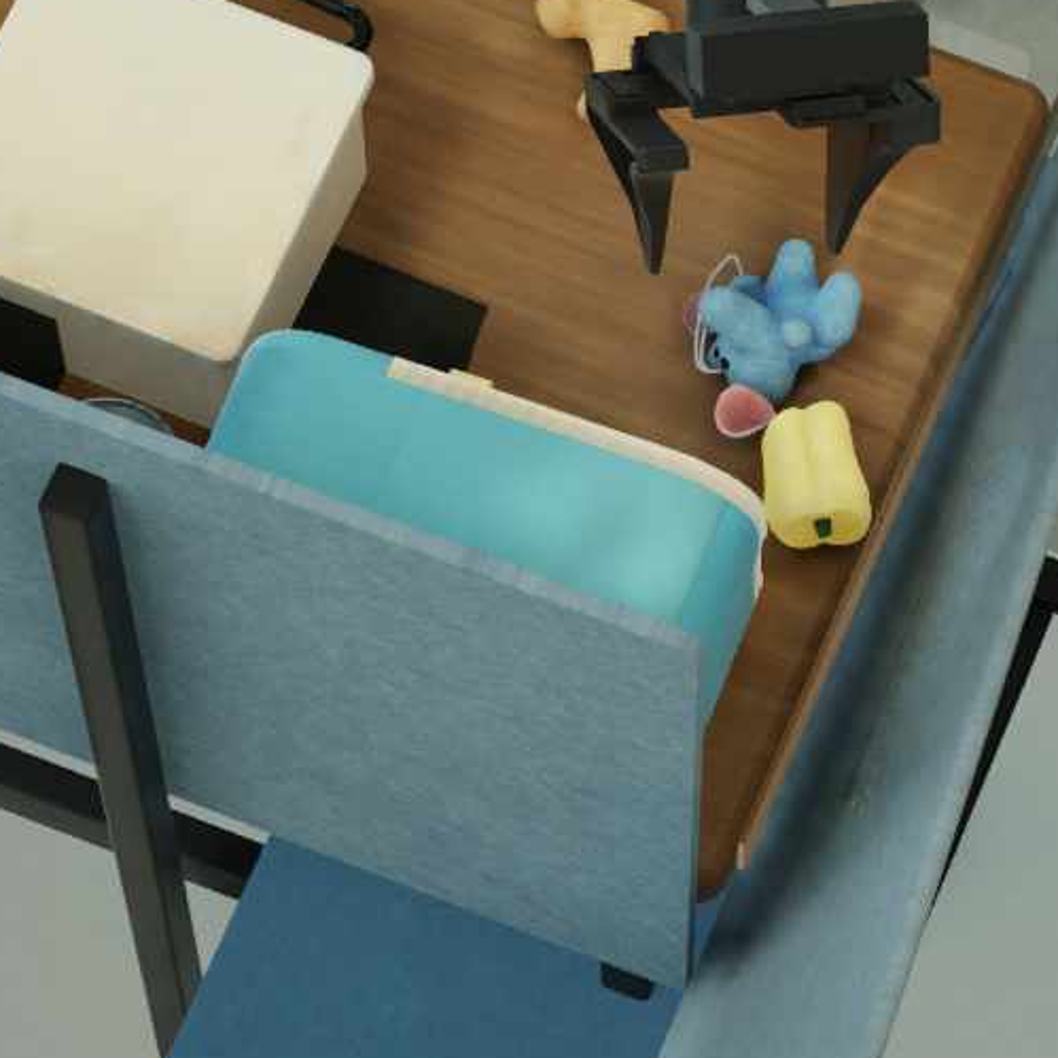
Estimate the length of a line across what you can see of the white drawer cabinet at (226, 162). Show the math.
Actual span ≈ 17.1 cm
Opposite edges: (136, 400), (281, 21)
Span in the image = √((281 - 136)² + (400 - 21)²) = 406 px
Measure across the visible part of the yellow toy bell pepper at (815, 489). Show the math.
Actual span ≈ 5.7 cm
Opposite edges: (808, 407), (821, 542)
Span in the image = √((821 - 808)² + (542 - 407)²) = 136 px
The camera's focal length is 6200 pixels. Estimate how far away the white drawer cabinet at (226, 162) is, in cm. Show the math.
Depth = focal length × actual span / span in the image = 6200 × 17.1 / 406 = 261.1 cm
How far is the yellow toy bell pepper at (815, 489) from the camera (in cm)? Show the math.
Depth = focal length × actual span / span in the image = 6200 × 5.7 / 136 = 259.9 cm
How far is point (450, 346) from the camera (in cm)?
261.4
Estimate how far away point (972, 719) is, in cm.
241.7
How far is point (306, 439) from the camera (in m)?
2.433
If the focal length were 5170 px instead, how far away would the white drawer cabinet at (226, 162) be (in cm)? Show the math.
Depth = focal length × actual span / span in the image = 5170 × 17.1 / 406 = 217.8 cm
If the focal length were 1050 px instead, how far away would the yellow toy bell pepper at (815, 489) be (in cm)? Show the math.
Depth = focal length × actual span / span in the image = 1050 × 5.7 / 136 = 44.0 cm
